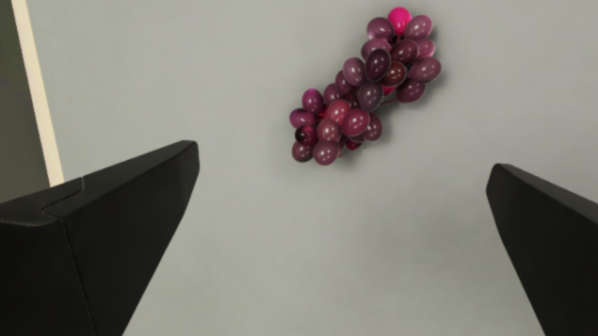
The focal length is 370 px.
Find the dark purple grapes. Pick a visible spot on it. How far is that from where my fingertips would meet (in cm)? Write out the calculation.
Where the fingertips would meet: pixel (344, 168), depth ≈ 11.2 cm
Dark purple grapes: pixel (322, 136), depth ≈ 26.5 cm
Forward = object depth − fingertip depth = 26.5 − 11.2 = 15.3 cm
Right of the fingertips ≈ -0.5 cm
Down from the fingertips ≈ -1.3 cm
Total distance = √(forward² + right² + down²) = √(15.3² + (-0.5)² + (-1.3)²) = 15.4 cm
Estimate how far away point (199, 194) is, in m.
0.344
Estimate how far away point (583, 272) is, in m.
0.075
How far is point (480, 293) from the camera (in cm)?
27.8
